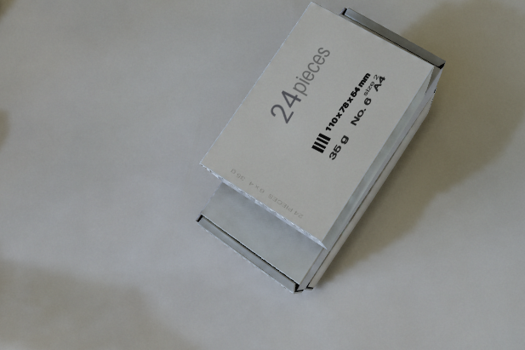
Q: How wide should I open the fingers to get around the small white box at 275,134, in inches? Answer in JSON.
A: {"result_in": 3.2}
